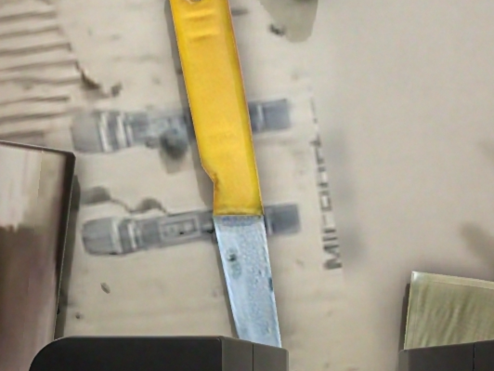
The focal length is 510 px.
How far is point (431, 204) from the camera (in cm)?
22.3
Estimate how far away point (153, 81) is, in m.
0.218
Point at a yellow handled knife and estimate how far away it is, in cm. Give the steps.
Location: (195, 42)
Endpoints: (199, 153), (253, 143)
Size in the image = √((253 - 199)² + (153 - 143)²) = 55 px
True size ≈ 2.2 cm
Depth = focal length × true size / size in the image = 510 × 2.2 / 55 = 20.4 cm
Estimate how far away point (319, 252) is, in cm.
22.5
